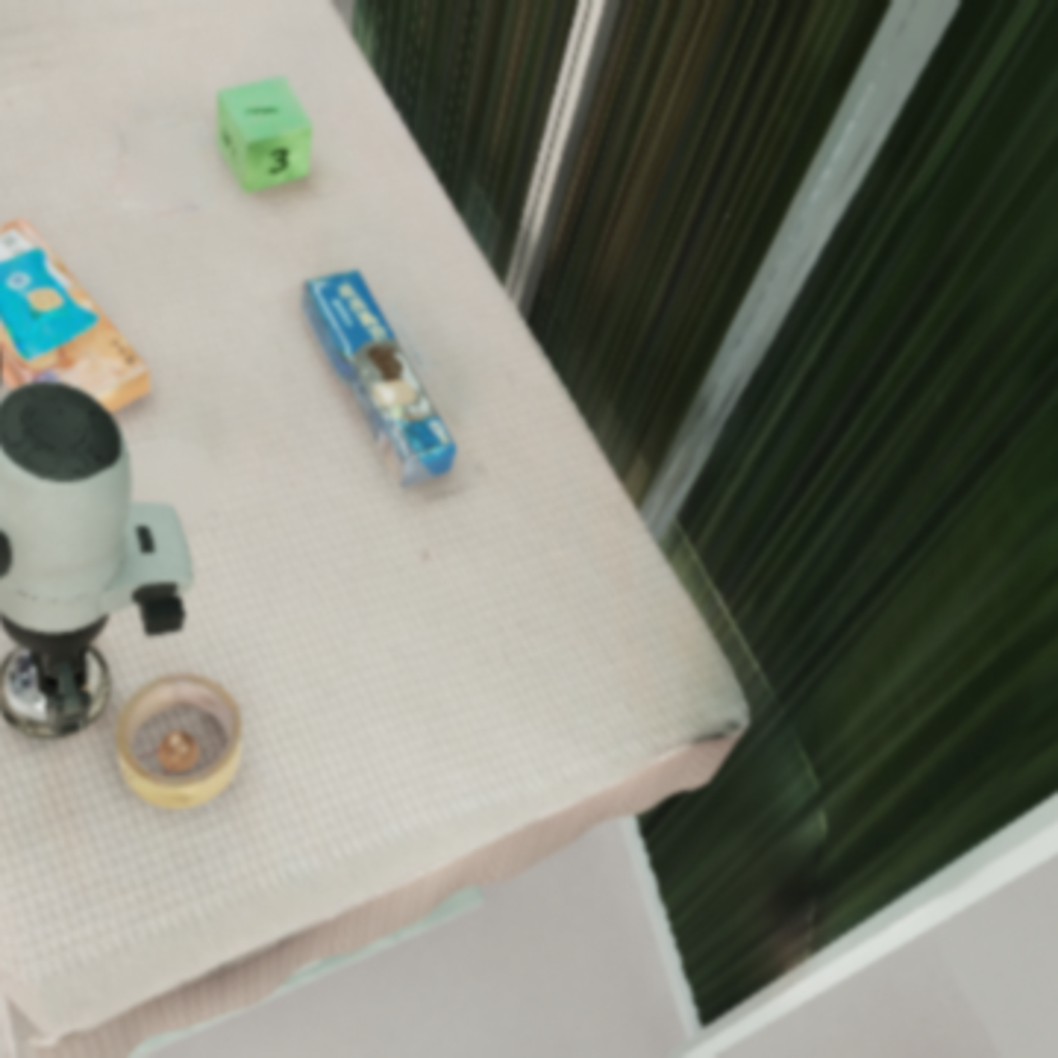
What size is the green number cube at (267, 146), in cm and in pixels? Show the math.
Actual size ~ 9.8 cm
Edge pixels: (251, 82), (277, 184)
Size in the image = sqrt((277 - 251)**2 + (184 - 82)**2) = 105 px
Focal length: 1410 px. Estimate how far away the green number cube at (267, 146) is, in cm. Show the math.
Distance from the camera = focal length * actual size / size in the image = 1410 * 9.8 / 105 = 131.6 cm
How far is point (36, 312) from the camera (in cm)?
120.6
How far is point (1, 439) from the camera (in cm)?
79.4
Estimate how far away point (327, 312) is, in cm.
128.8
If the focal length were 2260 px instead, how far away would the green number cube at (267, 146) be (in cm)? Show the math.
Distance from the camera = focal length * actual size / size in the image = 2260 * 9.8 / 105 = 210.9 cm
